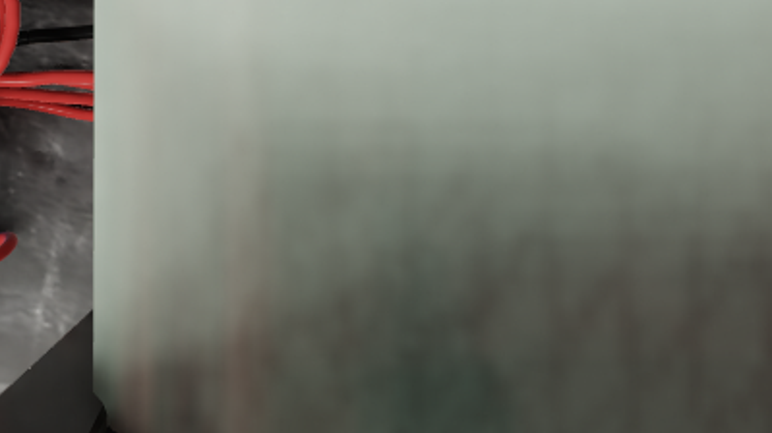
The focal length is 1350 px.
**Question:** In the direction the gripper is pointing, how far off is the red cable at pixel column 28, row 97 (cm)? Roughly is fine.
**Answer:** Approx. 13 cm.

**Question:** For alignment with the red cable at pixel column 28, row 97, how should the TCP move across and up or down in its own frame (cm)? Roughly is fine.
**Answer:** Left by 8 cm, down by 5 cm.

